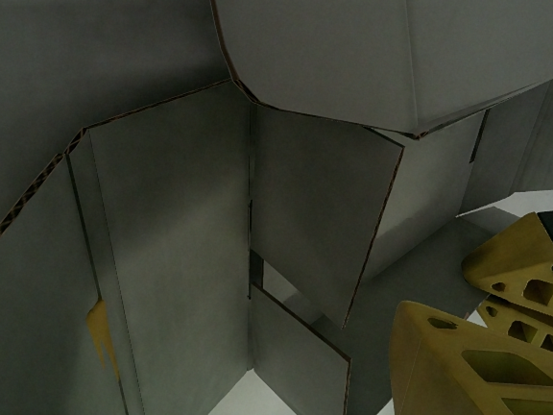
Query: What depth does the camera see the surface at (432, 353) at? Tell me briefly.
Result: 6.8 cm, roughly.
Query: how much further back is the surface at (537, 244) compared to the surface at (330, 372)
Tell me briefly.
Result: The surface at (537, 244) is 6.7 cm farther back.
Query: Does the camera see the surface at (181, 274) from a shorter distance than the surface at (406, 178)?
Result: yes
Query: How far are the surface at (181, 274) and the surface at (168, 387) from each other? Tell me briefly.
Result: I get 3.3 cm.
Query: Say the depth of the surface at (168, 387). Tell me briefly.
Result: 10.9 cm from the camera.
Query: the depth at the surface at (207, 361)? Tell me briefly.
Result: 12.1 cm or so.
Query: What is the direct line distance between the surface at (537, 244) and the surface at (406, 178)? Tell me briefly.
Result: The distance is about 5.8 cm.
